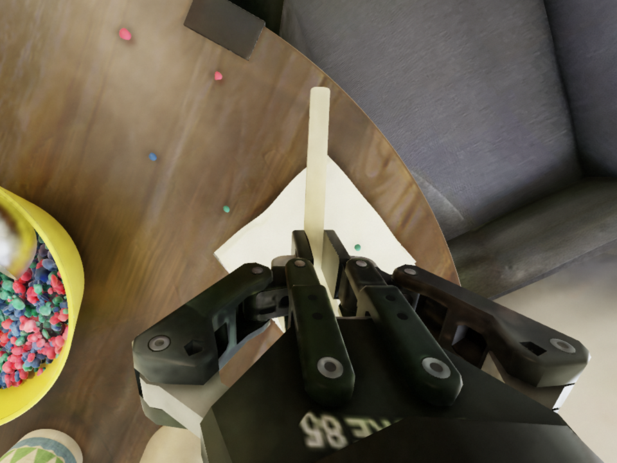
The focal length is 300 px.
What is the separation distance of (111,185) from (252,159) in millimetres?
111

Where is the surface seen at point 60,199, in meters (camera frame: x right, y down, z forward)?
(-0.192, -0.025, 0.204)

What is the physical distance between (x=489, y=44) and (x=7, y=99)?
1.15m

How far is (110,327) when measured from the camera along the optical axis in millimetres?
228

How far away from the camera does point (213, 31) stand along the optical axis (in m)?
0.20

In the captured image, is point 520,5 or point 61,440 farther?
point 520,5

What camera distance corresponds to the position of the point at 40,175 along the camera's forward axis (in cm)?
19.9

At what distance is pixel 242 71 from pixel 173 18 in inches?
2.32

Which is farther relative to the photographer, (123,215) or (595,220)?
(595,220)

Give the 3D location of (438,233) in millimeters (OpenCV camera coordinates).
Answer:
(104, 2, 262)

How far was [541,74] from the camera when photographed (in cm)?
99.7

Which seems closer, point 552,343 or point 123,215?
point 552,343

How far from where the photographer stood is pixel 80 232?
211 mm

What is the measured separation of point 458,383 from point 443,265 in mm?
209

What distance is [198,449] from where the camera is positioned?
22.2cm

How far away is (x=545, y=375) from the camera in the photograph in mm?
89

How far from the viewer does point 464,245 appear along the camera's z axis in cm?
97.4
